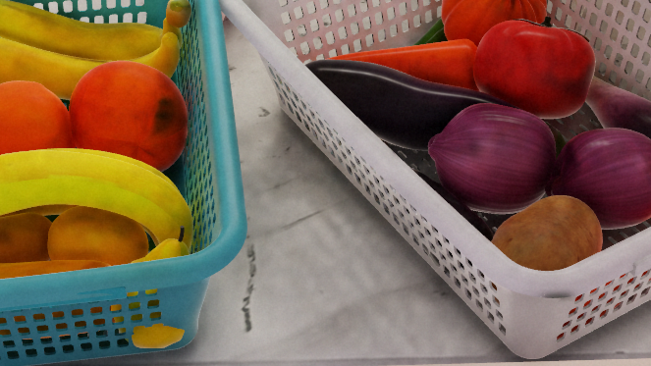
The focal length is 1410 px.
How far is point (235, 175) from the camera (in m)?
0.779
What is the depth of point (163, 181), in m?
0.821
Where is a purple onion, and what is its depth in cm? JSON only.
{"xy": [592, 159], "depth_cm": 83.7}
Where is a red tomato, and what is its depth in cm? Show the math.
Position in the image: (507, 68)
Edges: (481, 39), (588, 87)
Apparent span = sqrt((588 - 481)^2 + (87 - 39)^2) = 117 px
Real span: about 7.6 cm
Distance from the camera = focal length * real span / apparent span = 1410 * 7.6 / 117 = 91.6 cm
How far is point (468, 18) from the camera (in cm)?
97.4
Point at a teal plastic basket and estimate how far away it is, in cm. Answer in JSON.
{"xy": [220, 218], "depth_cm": 75.8}
